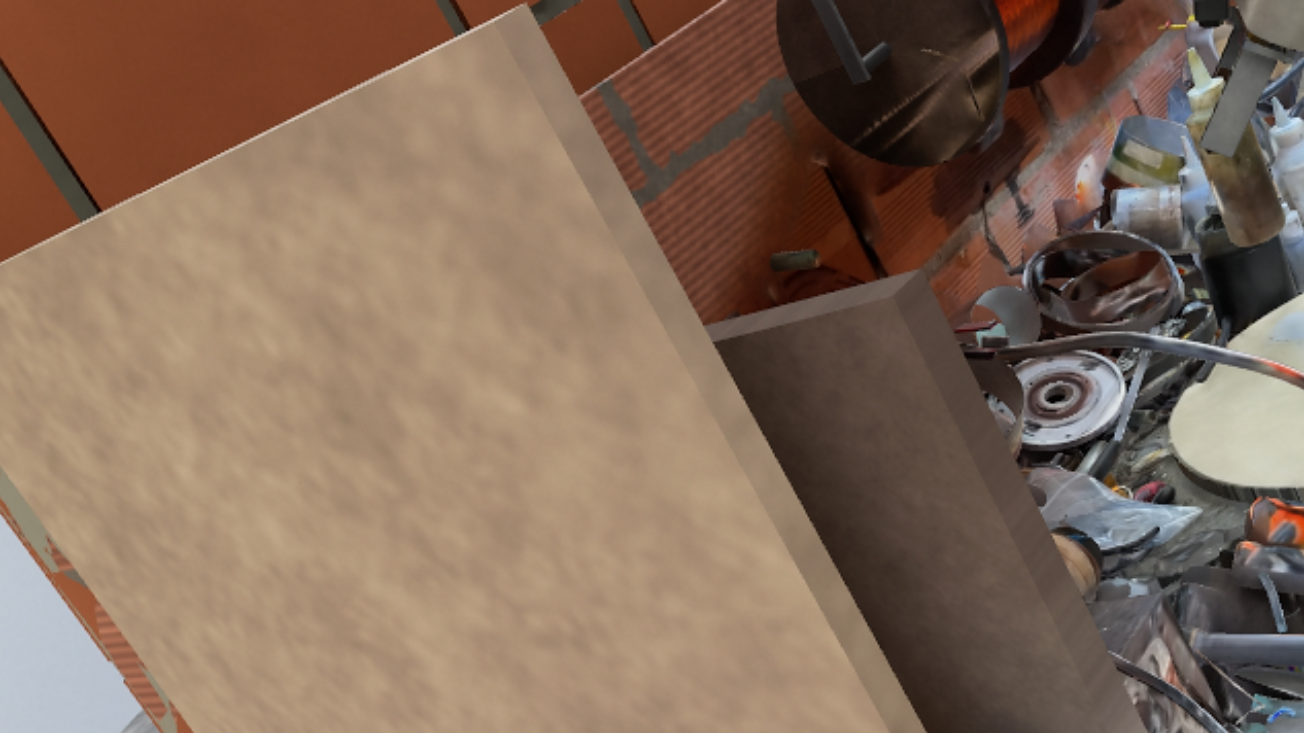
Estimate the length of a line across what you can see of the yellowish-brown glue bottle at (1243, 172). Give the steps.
Physical size ≈ 4.4 cm
Endpoints: (1209, 185), (1266, 164)
Size in pixels = √((1266 - 1209)² + (185 - 164)²) = 61 px
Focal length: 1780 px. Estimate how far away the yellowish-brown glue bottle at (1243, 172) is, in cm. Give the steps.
Distance = focal length · physical size / size in pixels = 1780 · 4.4 / 61 = 128.4 cm
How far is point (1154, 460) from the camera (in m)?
1.299
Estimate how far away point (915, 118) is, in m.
1.349
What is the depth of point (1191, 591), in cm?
100.3
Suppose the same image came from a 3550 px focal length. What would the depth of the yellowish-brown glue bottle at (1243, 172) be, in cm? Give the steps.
Distance = focal length · physical size / size in pixels = 3550 · 4.4 / 61 = 256.1 cm
